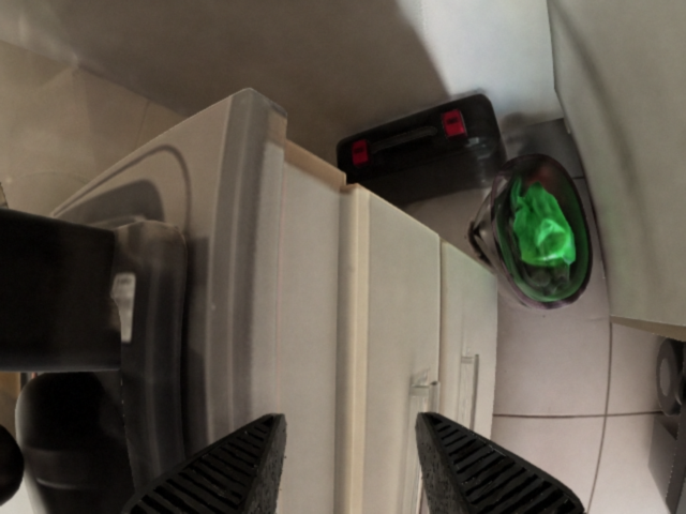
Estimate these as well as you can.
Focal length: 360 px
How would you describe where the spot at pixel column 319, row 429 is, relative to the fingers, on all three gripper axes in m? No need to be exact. Looks like 0.01 metres to the left, 0.06 metres down and 0.05 metres forward.
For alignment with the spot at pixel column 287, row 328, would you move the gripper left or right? I'm going with left.
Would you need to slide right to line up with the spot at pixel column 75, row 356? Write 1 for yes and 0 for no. 0
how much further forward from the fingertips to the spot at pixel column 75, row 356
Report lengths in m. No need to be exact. About 0.01 metres along the axis.
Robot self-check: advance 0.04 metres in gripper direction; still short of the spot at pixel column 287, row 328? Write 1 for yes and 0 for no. 1
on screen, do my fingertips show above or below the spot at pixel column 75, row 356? In the picture, the fingertips are below the spot at pixel column 75, row 356.
